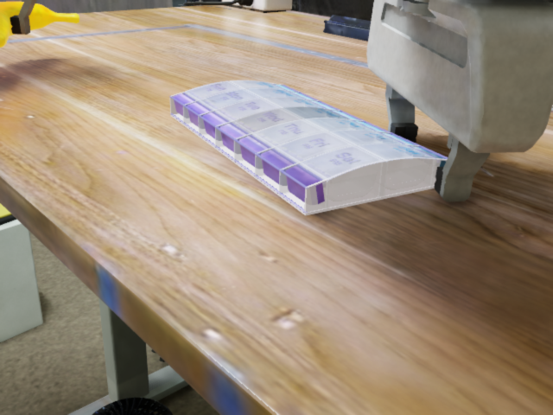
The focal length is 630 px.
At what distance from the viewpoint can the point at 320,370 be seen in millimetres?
239

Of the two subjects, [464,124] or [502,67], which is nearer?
[502,67]

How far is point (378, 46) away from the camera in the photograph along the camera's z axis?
1.524 feet

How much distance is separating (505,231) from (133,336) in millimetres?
1125

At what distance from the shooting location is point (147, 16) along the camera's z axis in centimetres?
109.3

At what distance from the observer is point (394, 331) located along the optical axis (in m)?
0.263

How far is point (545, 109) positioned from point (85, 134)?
333 mm

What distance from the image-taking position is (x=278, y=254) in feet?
1.053

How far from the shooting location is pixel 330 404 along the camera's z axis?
8.74 inches

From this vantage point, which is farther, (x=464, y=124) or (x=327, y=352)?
(x=464, y=124)

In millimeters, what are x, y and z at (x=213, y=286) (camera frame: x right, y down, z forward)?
(-29, 37, 291)

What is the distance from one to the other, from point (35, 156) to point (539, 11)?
33.2cm

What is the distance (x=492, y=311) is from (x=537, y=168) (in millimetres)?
206

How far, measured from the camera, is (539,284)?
0.301 m

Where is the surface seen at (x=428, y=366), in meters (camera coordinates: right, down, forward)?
(0.058, 0.061, 0.243)

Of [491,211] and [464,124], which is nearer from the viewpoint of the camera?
[464,124]

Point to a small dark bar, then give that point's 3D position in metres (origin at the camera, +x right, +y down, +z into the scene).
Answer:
[352,29], at (0.114, -0.264, 0.937)

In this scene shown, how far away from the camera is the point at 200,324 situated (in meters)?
0.264
